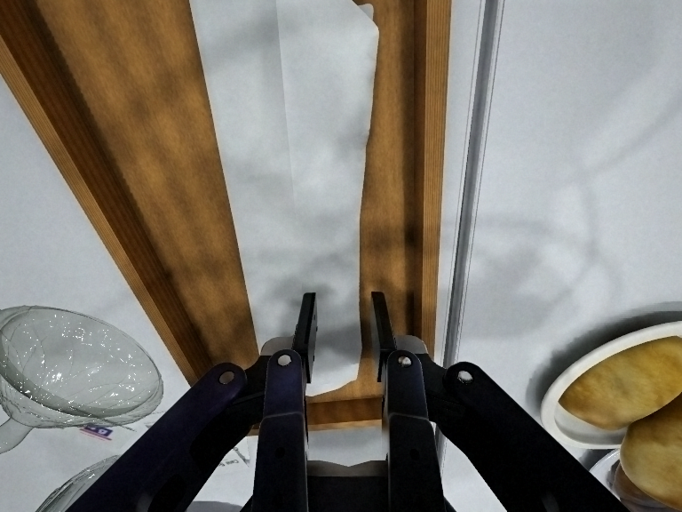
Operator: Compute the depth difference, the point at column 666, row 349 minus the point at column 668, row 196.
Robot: 2.3 cm
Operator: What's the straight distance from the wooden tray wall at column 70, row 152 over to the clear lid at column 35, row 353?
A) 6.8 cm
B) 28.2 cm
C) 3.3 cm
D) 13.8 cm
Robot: D) 13.8 cm
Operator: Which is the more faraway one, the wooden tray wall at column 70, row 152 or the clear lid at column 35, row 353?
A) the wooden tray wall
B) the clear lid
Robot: B) the clear lid
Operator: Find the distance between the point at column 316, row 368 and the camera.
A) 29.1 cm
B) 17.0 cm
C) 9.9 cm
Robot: B) 17.0 cm
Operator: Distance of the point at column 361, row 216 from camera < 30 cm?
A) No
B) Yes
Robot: B) Yes
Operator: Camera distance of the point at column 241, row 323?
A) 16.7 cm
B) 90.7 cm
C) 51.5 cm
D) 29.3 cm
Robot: A) 16.7 cm
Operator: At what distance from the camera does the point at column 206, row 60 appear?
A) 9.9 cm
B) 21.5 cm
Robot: A) 9.9 cm
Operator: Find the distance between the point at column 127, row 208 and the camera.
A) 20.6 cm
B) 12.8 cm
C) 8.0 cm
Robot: B) 12.8 cm
